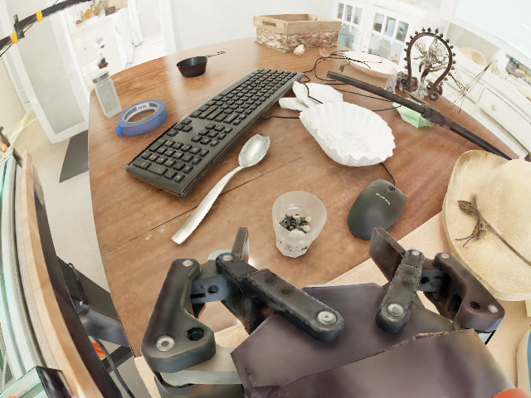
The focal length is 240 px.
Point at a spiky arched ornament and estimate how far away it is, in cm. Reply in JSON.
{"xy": [433, 55], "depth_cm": 38.0}
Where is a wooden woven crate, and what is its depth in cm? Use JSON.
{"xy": [268, 30], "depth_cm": 72.0}
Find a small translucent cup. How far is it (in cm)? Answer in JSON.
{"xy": [299, 200], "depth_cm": 24.9}
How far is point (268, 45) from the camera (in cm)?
76.0
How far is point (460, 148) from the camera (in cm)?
42.5
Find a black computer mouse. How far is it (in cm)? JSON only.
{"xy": [377, 199], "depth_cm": 27.4}
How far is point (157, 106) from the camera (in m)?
0.443
